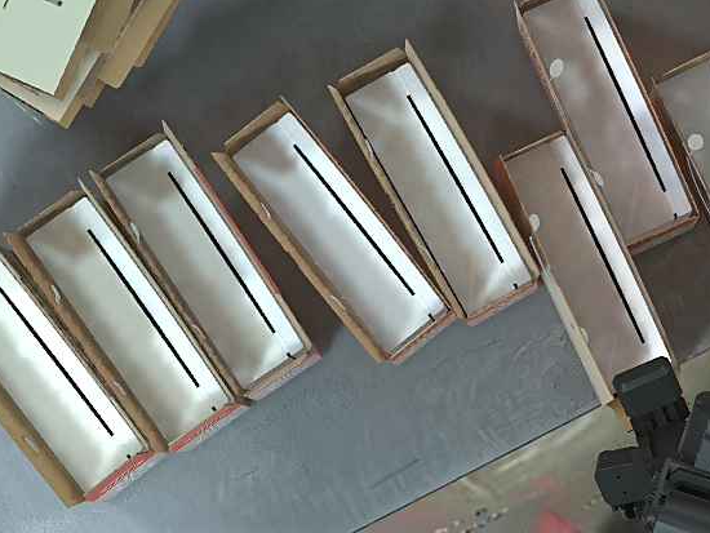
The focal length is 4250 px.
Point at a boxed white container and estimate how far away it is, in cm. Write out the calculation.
Location: (493, 254)
Opposite edges: (405, 207), (472, 169)
Span in the image = sqrt((472 - 405)^2 + (207 - 169)^2) = 77 px
Physical span: about 8.0 cm
Distance = focal length * physical span / span in the image = 4250 * 8.0 / 77 = 441.6 cm
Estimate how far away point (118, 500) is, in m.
4.63
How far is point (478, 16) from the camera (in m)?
4.68
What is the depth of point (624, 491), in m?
4.29
